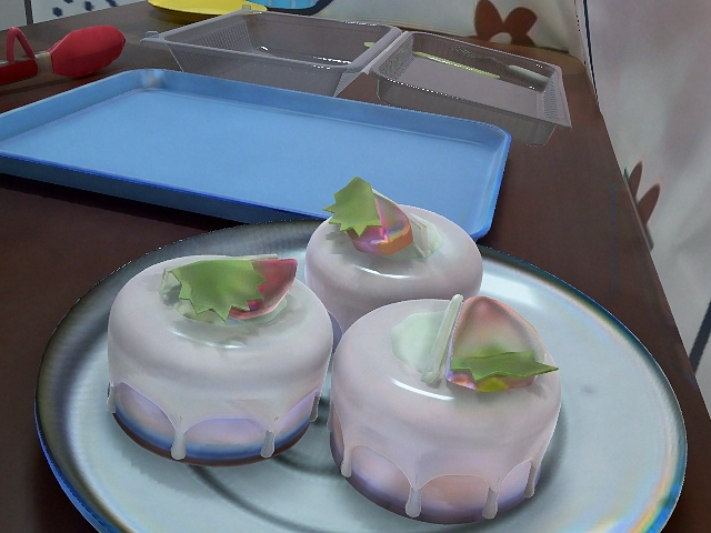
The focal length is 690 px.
would the pink cupcake at (204, 337) be more than 100 mm across -> no
Give me the range from the camera to the pink cupcake at (204, 337). I need it in millimetres. -> 187 mm
